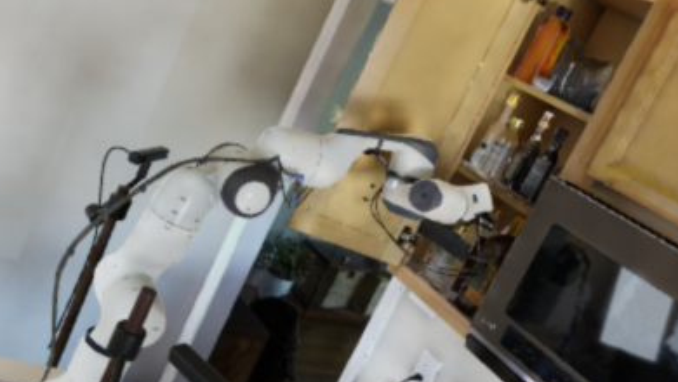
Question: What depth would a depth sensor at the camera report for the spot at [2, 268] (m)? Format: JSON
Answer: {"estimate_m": 2.80}

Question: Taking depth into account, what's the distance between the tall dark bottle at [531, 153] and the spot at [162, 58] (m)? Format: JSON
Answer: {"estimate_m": 1.44}

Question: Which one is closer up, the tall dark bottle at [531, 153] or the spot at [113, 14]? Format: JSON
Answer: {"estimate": "tall dark bottle at [531, 153]"}

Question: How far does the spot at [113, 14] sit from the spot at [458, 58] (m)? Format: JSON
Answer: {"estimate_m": 1.28}

